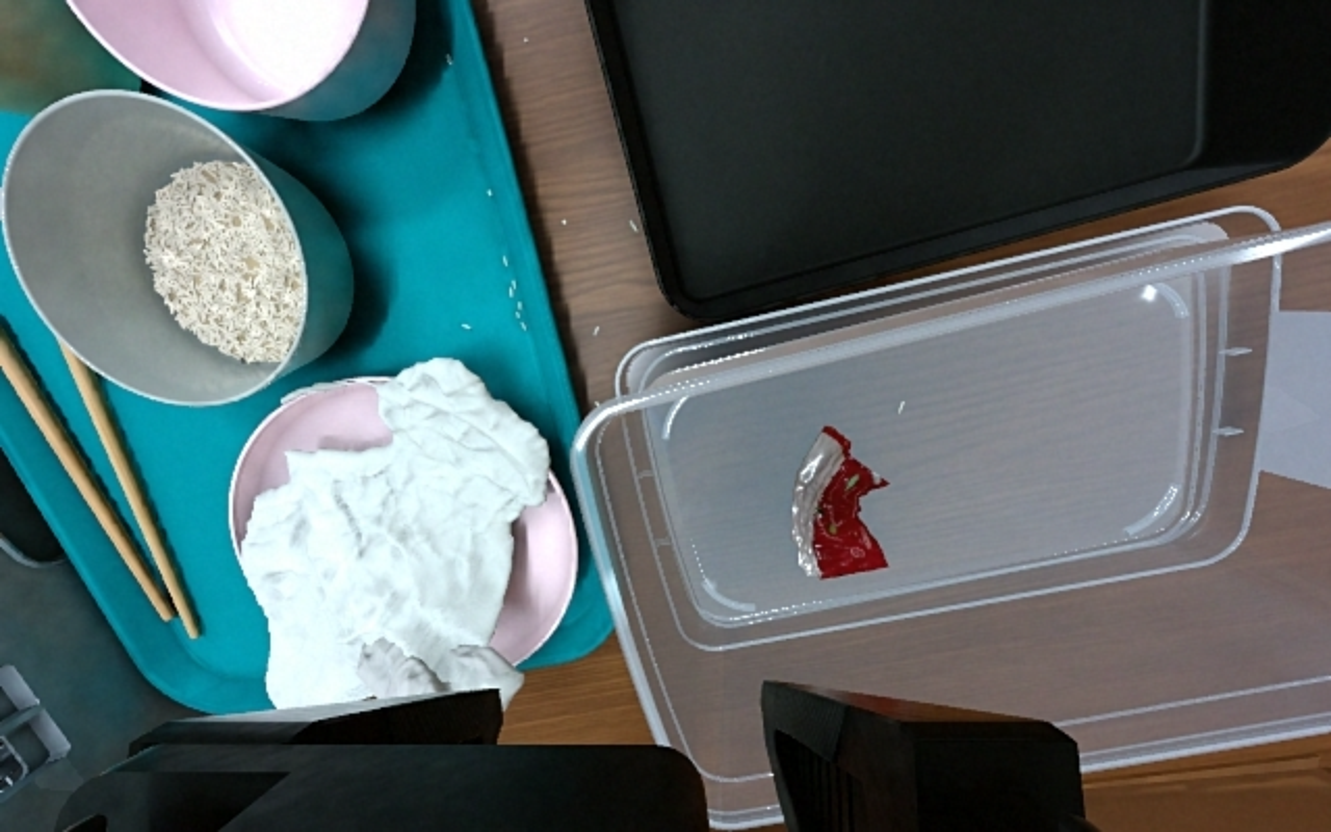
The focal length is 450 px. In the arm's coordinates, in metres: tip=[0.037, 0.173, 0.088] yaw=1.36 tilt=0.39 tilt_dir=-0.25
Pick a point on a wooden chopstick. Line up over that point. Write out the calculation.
Wooden chopstick: at (15, 360)
Spot straight below the gripper: (652, 536)
Error right in the image ~ -0.337 m
Error up in the image ~ 0.077 m
Image right, in the arm's axes = (cos(yaw), sin(yaw)) = (cos(1.36), sin(1.36)) = (0.209, 0.978)
Image up, in the arm's axes = (-sin(yaw), cos(yaw)) = (-0.978, 0.209)
Move = error right * image right + error up * image up = -0.337 * (0.209, 0.978) + 0.077 * (-0.978, 0.209) = (-0.146, -0.313) m
Goal = tip + move = (0.037, 0.173) + (-0.146, -0.313) = (-0.109, -0.140) m
Length of the move = sqrt((-0.146)**2 + (-0.313)**2) = 0.345 m
Lined up to begin with (within 0.02 m)? 0.345 >= 0.02, so no
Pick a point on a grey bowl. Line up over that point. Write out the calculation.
Grey bowl: at (86, 177)
Spot straight below the gripper: (652, 536)
Error right in the image ~ -0.238 m
Error up in the image ~ 0.159 m
Image right, in the arm's axes = (cos(yaw), sin(yaw)) = (cos(1.36), sin(1.36)) = (0.209, 0.978)
Image up, in the arm's axes = (-sin(yaw), cos(yaw)) = (-0.978, 0.209)
Move = error right * image right + error up * image up = -0.238 * (0.209, 0.978) + 0.159 * (-0.978, 0.209) = (-0.205, -0.200) m
Goal = tip + move = (0.037, 0.173) + (-0.205, -0.200) = (-0.168, -0.027) m
Length of the move = sqrt((-0.205)**2 + (-0.200)**2) = 0.286 m
Lined up to begin with (within 0.02 m)? 0.286 >= 0.02, so no
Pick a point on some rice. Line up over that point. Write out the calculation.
Rice: at (246, 277)
Spot straight below the gripper: (652, 536)
Error right in the image ~ -0.197 m
Error up in the image ~ 0.119 m
Image right, in the arm's axes = (cos(yaw), sin(yaw)) = (cos(1.36), sin(1.36)) = (0.209, 0.978)
Image up, in the arm's axes = (-sin(yaw), cos(yaw)) = (-0.978, 0.209)
Move = error right * image right + error up * image up = -0.197 * (0.209, 0.978) + 0.119 * (-0.978, 0.209) = (-0.158, -0.168) m
Goal = tip + move = (0.037, 0.173) + (-0.158, -0.168) = (-0.121, 0.005) m
Length of the move = sqrt((-0.158)**2 + (-0.168)**2) = 0.231 m
Lined up to begin with (within 0.02 m)? 0.231 >= 0.02, so no
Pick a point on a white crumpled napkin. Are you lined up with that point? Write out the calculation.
White crumpled napkin: at (392, 573)
Spot straight below the gripper: (652, 536)
Error right in the image ~ -0.134 m
Error up in the image ~ -0.026 m
Image right, in the arm's axes = (cos(yaw), sin(yaw)) = (cos(1.36), sin(1.36)) = (0.209, 0.978)
Image up, in the arm's axes = (-sin(yaw), cos(yaw)) = (-0.978, 0.209)
Move = error right * image right + error up * image up = -0.134 * (0.209, 0.978) + (-0.026) * (-0.978, 0.209) = (-0.003, -0.136) m
Goal = tip + move = (0.037, 0.173) + (-0.003, -0.136) = (0.034, 0.037) m
Length of the move = sqrt((-0.003)**2 + (-0.136)**2) = 0.136 m
Lined up (within 0.02 m)? 0.136 >= 0.02, so no
